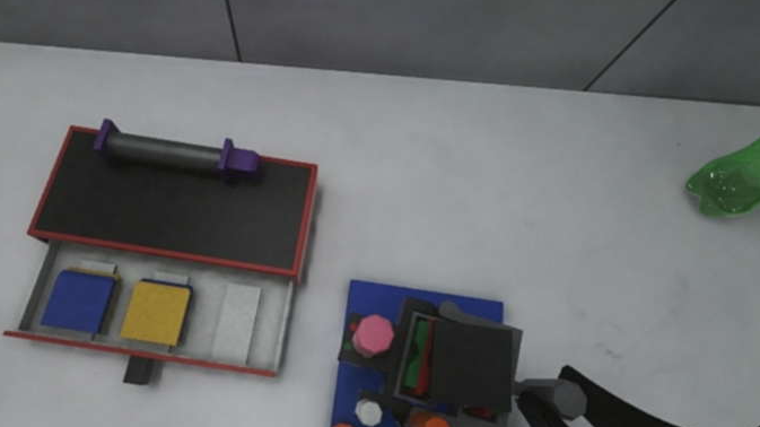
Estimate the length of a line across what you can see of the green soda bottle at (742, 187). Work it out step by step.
Actual size ~ 6.1 cm
Edge pixels: (726, 155), (754, 210)
Size in pixels = sqrt((754 - 726)**2 + (210 - 155)**2) = 62 px
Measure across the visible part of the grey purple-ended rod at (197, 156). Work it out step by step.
Actual size ~ 13.8 cm
Edge pixels: (96, 140), (260, 167)
Size in pixels = sqrt((260 - 96)**2 + (167 - 140)**2) = 166 px
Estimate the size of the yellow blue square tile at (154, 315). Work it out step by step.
Actual size ~ 5.0 cm
Edge pixels: (150, 342), (160, 284)
Size in pixels = sqrt((160 - 150)**2 + (342 - 284)**2) = 59 px
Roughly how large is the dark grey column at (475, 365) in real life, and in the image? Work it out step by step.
Actual size ~ 4.9 cm
Edge pixels: (427, 359), (511, 371)
Size in pixels = sqrt((511 - 427)**2 + (371 - 359)**2) = 85 px
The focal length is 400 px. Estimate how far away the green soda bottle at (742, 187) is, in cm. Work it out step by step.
Distance from the camera = focal length * actual size / size in pixels = 400 * 6.1 / 62 = 39.4 cm
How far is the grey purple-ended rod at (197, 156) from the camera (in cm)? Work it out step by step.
Distance from the camera = focal length * actual size / size in pixels = 400 * 13.8 / 166 = 33.3 cm
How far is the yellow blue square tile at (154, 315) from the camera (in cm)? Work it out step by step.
Distance from the camera = focal length * actual size / size in pixels = 400 * 5.0 / 59 = 33.9 cm
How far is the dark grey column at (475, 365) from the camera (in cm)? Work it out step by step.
Distance from the camera = focal length * actual size / size in pixels = 400 * 4.9 / 85 = 23.1 cm
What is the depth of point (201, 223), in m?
0.35
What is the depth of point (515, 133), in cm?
44.4
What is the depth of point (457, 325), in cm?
23.4
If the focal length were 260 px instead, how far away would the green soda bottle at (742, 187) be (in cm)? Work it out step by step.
Distance from the camera = focal length * actual size / size in pixels = 260 * 6.1 / 62 = 25.6 cm
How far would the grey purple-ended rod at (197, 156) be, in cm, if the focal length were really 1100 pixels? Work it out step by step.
Distance from the camera = focal length * actual size / size in pixels = 1100 * 13.8 / 166 = 91.4 cm
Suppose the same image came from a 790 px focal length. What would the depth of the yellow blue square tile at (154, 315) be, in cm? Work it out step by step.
Distance from the camera = focal length * actual size / size in pixels = 790 * 5.0 / 59 = 66.9 cm
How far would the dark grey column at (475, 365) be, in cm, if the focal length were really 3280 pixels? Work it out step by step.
Distance from the camera = focal length * actual size / size in pixels = 3280 * 4.9 / 85 = 189.1 cm
